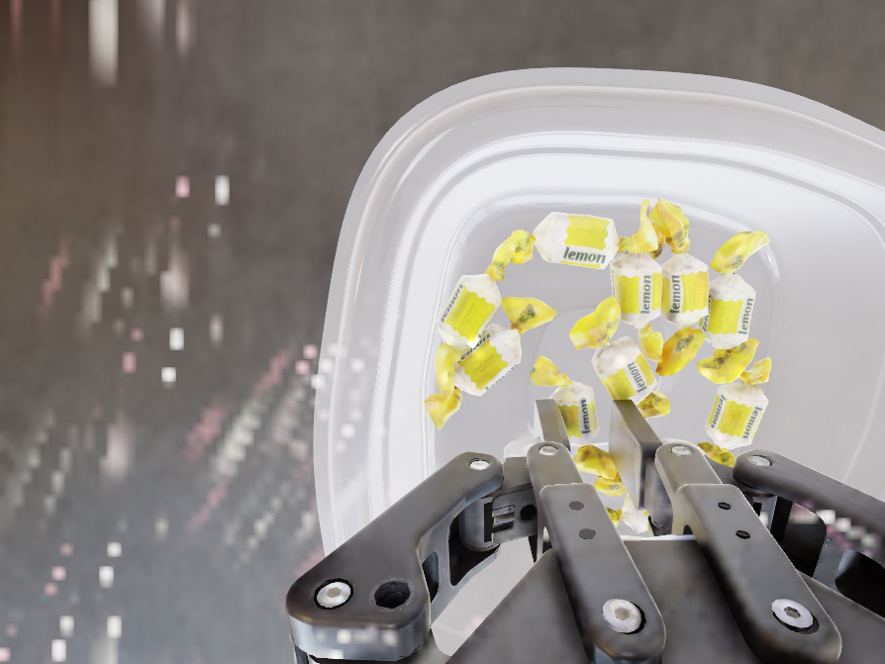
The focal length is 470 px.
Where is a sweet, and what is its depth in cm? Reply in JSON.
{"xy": [503, 358], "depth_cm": 15.4}
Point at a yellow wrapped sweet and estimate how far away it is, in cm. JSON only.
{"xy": [740, 425], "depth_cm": 17.6}
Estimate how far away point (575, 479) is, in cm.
11.0
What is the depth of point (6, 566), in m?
0.17
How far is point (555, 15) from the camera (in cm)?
13.7
